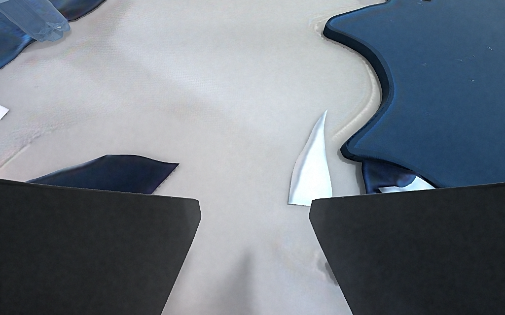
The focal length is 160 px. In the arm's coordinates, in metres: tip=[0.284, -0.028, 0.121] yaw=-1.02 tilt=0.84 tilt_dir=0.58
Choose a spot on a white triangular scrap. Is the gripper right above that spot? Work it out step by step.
White triangular scrap: at (312, 174)
Spot straight below the gripper: (256, 216)
Offset right in the image ≈ 0.064 m
Offset up in the image ≈ 0.044 m
Image right, in the arm's axes = (cos(yaw), sin(yaw)) = (cos(-1.02), sin(-1.02)) = (0.523, -0.852)
Image up, in the arm's axes = (-sin(yaw), cos(yaw)) = (0.852, 0.523)
Move = offset right · image right + offset up · image up = 0.064 · (0.523, -0.852) + 0.044 · (0.852, 0.523) = (0.071, -0.032) m
Goal = tip + move = (0.284, -0.028) + (0.071, -0.032) = (0.355, -0.060) m
Distance to move = √(0.071² + (-0.032)²) = 0.078 m
Lined up (within 0.02 m)? 0.078 ≥ 0.02, so no
